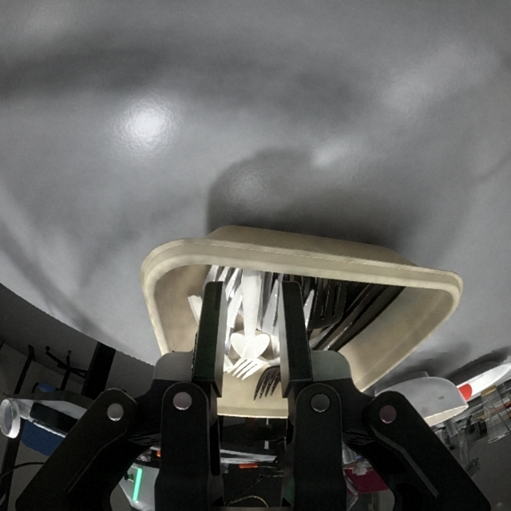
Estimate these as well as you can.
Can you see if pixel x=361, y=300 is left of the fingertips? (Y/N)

N

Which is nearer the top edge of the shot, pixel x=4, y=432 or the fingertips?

The fingertips are nearer the top of the shot than pixel x=4, y=432.

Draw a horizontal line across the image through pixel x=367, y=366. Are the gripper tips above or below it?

In the image, the gripper tips are above pixel x=367, y=366.

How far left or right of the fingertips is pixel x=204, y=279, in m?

0.028 m left, roughly.

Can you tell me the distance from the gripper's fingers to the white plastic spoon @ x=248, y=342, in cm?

Estimated at 12.6 cm.

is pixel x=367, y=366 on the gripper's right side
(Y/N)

Y

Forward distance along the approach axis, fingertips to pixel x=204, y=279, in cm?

3.5 cm ahead.

